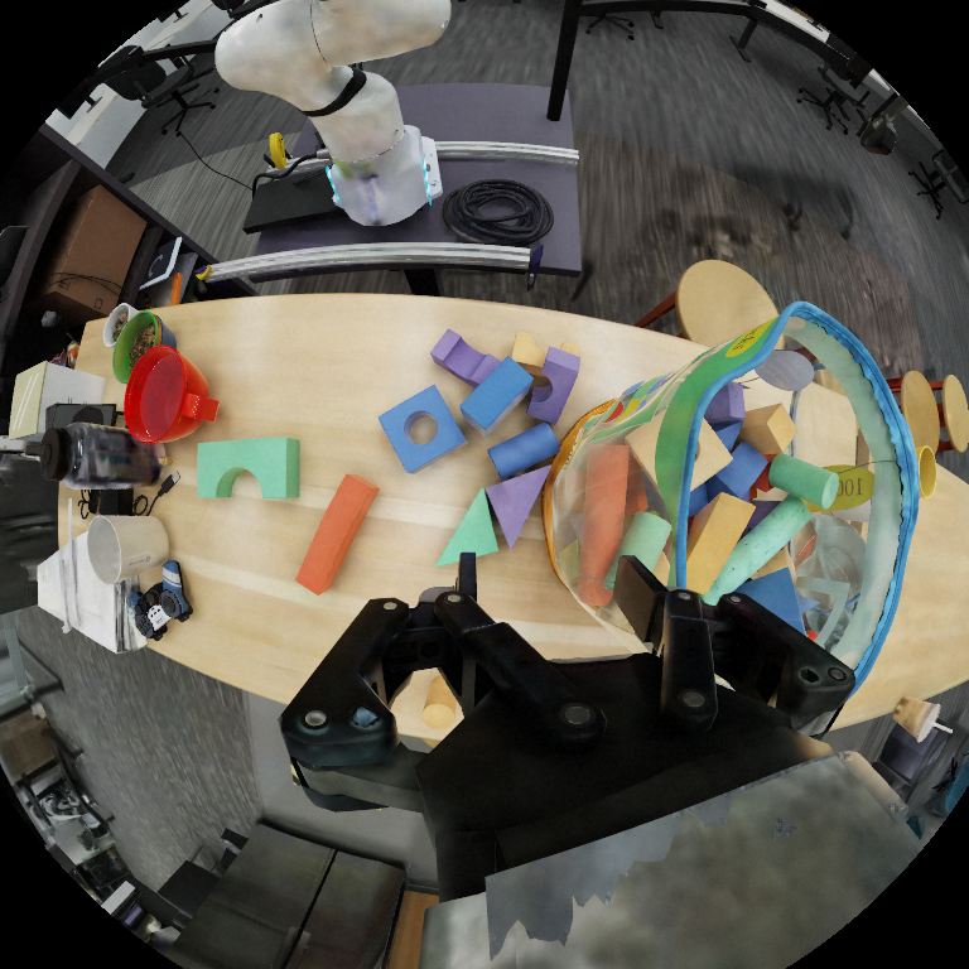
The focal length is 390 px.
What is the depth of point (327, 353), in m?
0.470
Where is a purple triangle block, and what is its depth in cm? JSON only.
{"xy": [519, 505], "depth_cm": 43.0}
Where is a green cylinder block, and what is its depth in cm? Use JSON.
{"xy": [780, 476], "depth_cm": 32.8}
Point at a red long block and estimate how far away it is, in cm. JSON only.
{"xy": [328, 549], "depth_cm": 43.2}
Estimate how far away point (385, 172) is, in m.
0.409
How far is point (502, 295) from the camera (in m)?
1.509
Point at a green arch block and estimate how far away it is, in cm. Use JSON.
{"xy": [280, 456], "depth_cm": 43.4}
